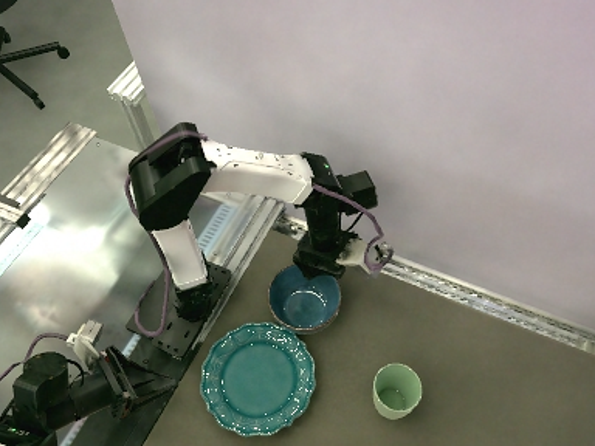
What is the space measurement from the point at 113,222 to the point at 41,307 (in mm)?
232

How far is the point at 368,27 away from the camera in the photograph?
71.0 cm

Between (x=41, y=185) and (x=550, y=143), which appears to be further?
(x=41, y=185)

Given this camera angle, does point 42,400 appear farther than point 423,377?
No

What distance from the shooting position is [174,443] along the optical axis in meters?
0.903

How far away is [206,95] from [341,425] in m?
0.658

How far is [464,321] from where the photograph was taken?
3.303 ft

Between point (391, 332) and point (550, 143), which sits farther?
point (391, 332)

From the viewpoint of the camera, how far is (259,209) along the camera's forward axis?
1.174m

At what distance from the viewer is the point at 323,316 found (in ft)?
3.323

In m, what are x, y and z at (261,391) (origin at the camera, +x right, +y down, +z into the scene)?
(-0.066, 0.306, 0.937)

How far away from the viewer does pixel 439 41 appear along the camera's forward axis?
0.678 m

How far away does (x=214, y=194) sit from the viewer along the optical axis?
1.193 metres

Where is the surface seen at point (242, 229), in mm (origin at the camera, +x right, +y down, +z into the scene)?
(-121, 15, 1137)

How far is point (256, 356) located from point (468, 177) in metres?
0.504

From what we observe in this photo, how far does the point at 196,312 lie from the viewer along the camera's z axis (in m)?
0.970

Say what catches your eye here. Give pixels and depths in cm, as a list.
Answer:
- teal scalloped plate [279, 377]: 95.0 cm
- green cup [394, 380]: 91.2 cm

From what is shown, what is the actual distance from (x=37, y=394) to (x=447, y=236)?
74.2 centimetres
